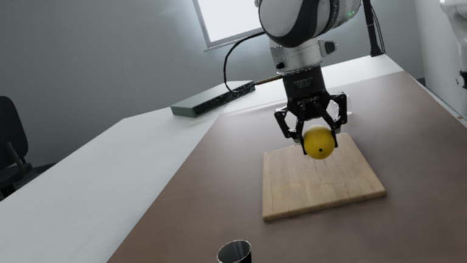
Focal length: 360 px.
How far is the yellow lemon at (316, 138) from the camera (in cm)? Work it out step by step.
Real size ≈ 7.2 cm
Edges: (311, 126), (325, 158)
Apparent size = √((325 − 311)² + (158 − 126)²) = 35 px
Depth = focal length × real size / apparent size = 360 × 7.2 / 35 = 74.1 cm
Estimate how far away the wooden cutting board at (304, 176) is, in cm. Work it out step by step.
Real size ≈ 23.8 cm
Edges: (262, 186), (368, 163)
Apparent size = √((368 − 262)² + (186 − 163)²) = 108 px
Depth = focal length × real size / apparent size = 360 × 23.8 / 108 = 79.3 cm
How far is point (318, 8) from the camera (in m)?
0.50
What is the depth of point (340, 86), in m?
1.49
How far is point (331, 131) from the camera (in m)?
0.71
